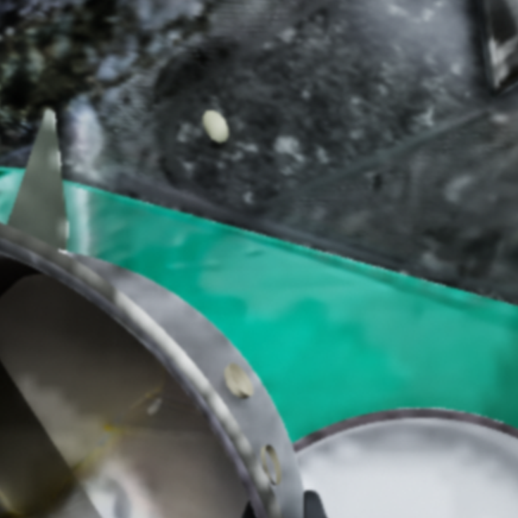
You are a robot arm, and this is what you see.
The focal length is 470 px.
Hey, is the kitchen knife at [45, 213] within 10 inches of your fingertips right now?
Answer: Yes.
